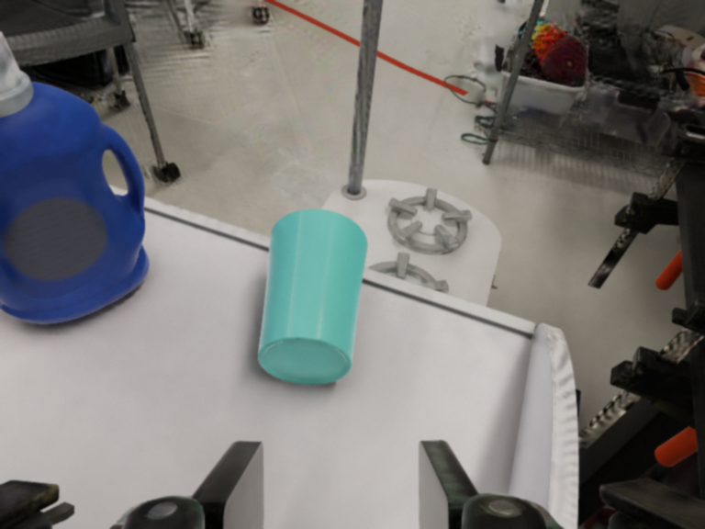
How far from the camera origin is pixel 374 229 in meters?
0.873

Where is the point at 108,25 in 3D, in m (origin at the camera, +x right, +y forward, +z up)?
(-0.584, 1.278, 0.573)

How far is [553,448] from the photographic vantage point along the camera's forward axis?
175mm

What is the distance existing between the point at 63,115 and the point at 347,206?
2.346 ft

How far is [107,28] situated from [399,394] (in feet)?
4.428

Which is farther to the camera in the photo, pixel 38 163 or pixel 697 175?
pixel 697 175

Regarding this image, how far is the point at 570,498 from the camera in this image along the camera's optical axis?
0.531ft

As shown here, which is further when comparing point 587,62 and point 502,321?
point 587,62

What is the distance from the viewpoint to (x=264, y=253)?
0.294 metres

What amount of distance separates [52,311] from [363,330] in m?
0.142

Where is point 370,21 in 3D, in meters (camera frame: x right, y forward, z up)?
(0.024, 0.707, 0.322)

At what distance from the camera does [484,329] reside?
0.270 m

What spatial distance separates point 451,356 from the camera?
0.257 m

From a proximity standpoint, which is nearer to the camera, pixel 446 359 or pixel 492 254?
pixel 446 359

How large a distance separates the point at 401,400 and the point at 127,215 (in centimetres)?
15.2

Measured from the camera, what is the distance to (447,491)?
95mm

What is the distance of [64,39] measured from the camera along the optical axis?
4.011ft
